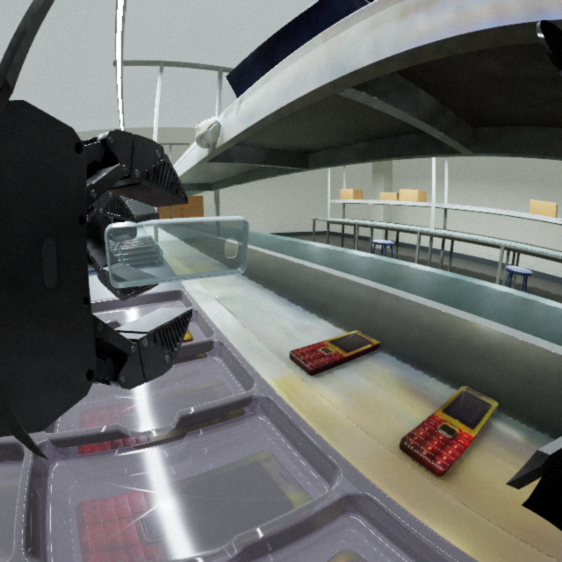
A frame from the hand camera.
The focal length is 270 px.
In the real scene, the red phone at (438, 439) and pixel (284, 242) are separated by one thousand four hundred seventy-five millimetres, point to point.
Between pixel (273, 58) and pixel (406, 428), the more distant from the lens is pixel (273, 58).
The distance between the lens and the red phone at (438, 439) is one hundred ninety-two millimetres.
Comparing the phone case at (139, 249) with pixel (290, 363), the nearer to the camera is the phone case at (139, 249).
